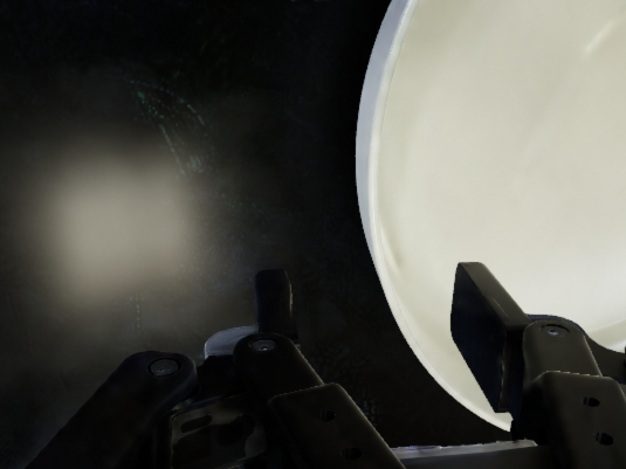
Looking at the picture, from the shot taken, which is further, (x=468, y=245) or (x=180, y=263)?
(x=468, y=245)

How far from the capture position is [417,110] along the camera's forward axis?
285mm

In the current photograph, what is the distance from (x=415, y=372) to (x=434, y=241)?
76mm

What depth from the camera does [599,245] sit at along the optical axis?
337mm

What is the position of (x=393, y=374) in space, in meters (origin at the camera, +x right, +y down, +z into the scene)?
(0.042, 0.073, 0.337)

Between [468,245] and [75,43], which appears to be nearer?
[75,43]

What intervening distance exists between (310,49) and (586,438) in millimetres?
215

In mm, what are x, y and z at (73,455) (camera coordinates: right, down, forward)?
(-34, 32, 92)

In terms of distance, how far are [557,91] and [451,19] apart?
6.6cm

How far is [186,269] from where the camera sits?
0.943 feet

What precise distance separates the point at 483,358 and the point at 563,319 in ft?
0.065

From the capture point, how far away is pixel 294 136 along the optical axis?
0.927 ft

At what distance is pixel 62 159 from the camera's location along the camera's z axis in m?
0.259

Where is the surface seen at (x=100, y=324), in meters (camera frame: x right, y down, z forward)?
(-0.094, 0.040, 0.284)

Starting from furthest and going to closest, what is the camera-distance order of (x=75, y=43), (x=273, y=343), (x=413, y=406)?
1. (x=413, y=406)
2. (x=75, y=43)
3. (x=273, y=343)

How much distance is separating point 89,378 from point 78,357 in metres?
0.012

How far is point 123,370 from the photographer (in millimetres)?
113

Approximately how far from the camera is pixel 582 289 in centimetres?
34.3

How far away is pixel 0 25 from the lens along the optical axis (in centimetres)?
23.8

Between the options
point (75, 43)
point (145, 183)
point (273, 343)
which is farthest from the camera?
point (145, 183)

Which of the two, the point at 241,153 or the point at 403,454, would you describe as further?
the point at 241,153

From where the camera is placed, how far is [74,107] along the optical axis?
254 mm
